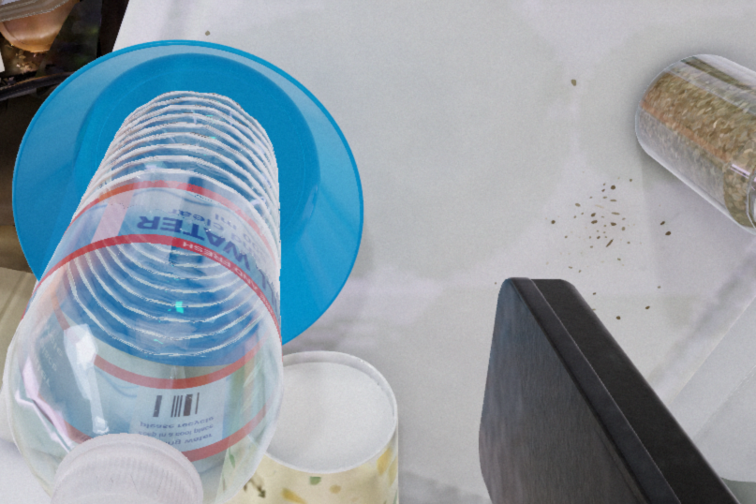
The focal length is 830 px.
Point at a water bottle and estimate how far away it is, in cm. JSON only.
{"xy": [132, 276], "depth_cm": 17.1}
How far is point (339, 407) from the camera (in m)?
0.309
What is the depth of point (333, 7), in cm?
29.4
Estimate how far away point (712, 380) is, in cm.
42.8
